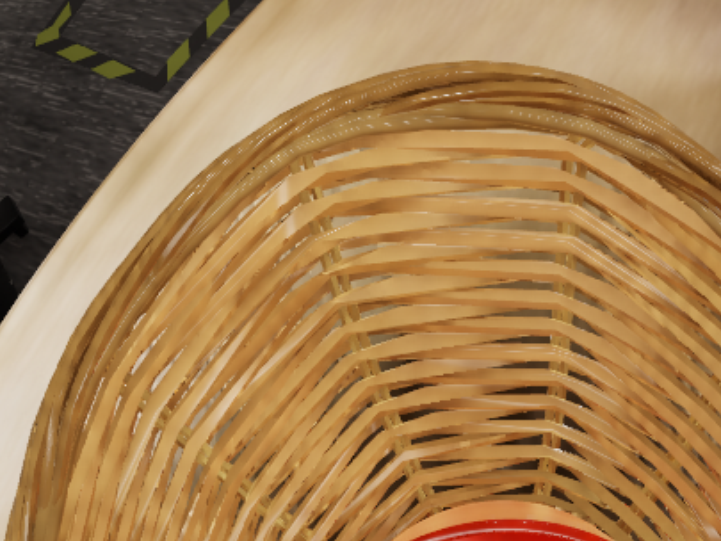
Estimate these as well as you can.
Report the depth value at the spot at 315,111. In cm, please.

10.1 cm

Distance of the spot at 622,431 from the lens, in cm?

11.2 cm

How far is the wicker basket @ 121,500 to the spot at 315,111, in cm?

6.8 cm

Need the closer of the spot at 684,96 and the spot at 481,77 to the camera.

the spot at 481,77

